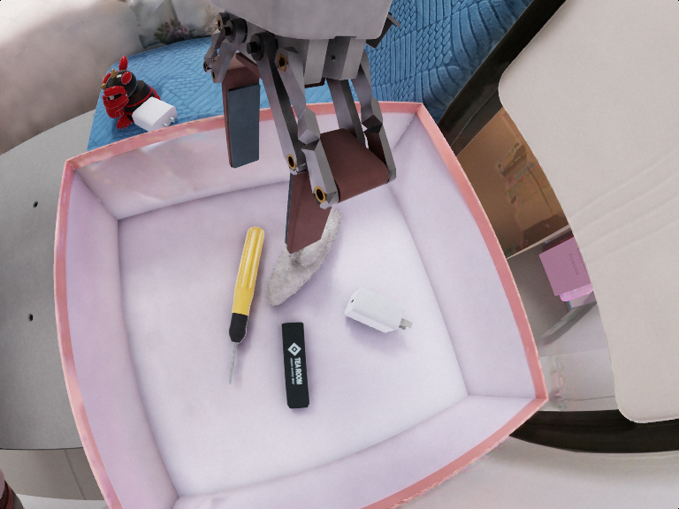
In camera coordinates, the black rectangular bar near (290, 353) has a depth of 24.9 cm.
From where the picture was taken, the wide white charger near (150, 111) is about 29.7 cm away.
For the point at (378, 364) versus the point at (308, 502), the deeper object is the point at (378, 364).
The distance separating the wide white charger near (150, 111) and the black rectangular bar near (290, 353) is roughly 34.9 cm.
The estimated depth of the small white charger near (361, 309) from the camera is 25.3 cm.
